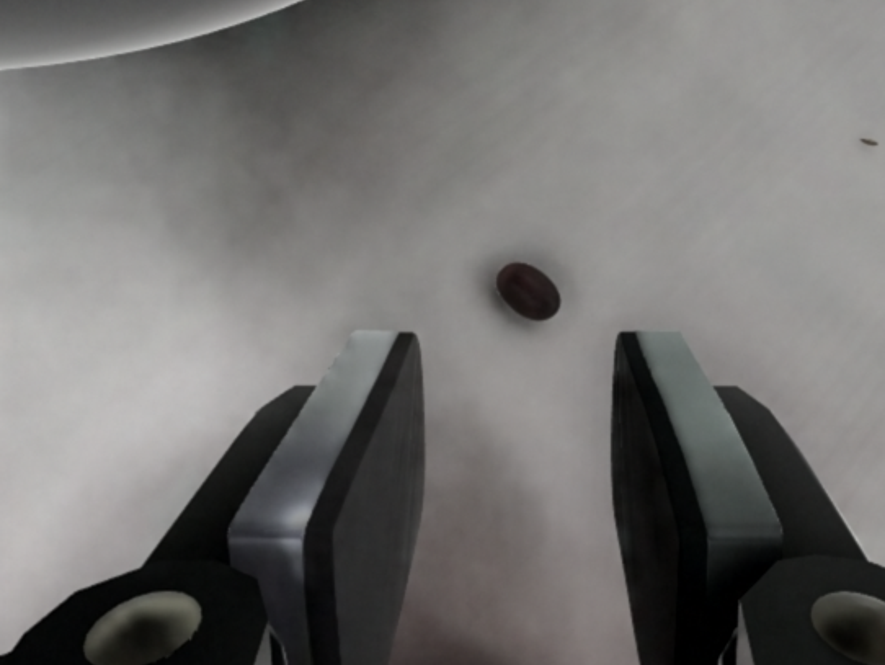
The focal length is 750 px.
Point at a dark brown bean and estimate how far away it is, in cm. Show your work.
Pixel: (521, 278)
Endpoints: (503, 266), (553, 316)
Size in the image = √((553 - 503)² + (316 - 266)²) = 71 px
True size ≈ 1.1 cm
Distance = focal length × true size / size in the image = 750 × 1.1 / 71 = 11.6 cm
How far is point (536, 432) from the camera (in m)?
0.127
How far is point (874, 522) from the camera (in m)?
0.129
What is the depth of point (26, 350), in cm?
12.5
